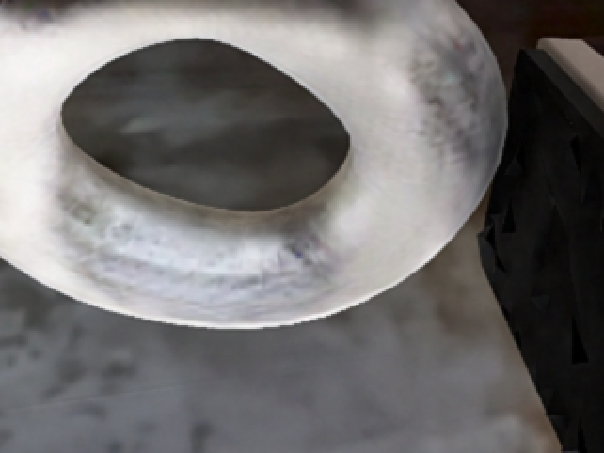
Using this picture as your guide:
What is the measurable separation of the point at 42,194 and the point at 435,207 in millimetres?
35

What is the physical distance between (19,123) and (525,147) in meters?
0.043

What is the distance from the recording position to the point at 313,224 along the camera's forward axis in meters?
0.095

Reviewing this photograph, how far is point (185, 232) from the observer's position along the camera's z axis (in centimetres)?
9.4

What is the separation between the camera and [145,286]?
0.306 feet

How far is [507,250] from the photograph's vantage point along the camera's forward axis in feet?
0.296

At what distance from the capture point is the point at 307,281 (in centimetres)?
9.5

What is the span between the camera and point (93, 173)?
0.297 feet

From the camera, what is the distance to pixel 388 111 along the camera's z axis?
8.1cm

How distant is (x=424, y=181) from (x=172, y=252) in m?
0.024

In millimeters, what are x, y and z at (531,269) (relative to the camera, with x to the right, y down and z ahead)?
(19, 4, 82)

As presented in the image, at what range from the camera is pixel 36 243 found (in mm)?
88

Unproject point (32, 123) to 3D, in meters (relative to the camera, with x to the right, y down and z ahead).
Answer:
(-0.022, -0.009, 0.081)

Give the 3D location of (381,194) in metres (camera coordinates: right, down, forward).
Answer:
(0.007, -0.003, 0.089)

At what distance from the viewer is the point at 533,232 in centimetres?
8.1
